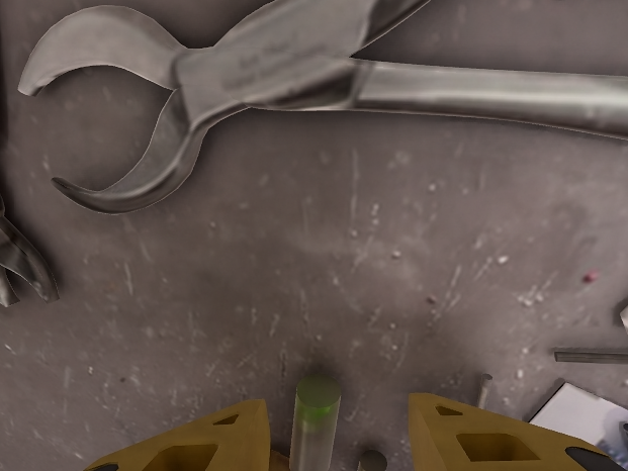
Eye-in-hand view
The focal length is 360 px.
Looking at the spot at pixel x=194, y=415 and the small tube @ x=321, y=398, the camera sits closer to the small tube @ x=321, y=398.
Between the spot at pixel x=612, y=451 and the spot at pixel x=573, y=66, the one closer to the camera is the spot at pixel x=573, y=66.
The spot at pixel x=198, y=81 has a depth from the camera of 6.7 centimetres.
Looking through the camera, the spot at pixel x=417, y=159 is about 7.5 centimetres away.
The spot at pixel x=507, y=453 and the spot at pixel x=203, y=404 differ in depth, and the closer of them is the spot at pixel x=507, y=453.
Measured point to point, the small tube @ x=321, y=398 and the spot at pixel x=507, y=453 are 4.1 centimetres apart.
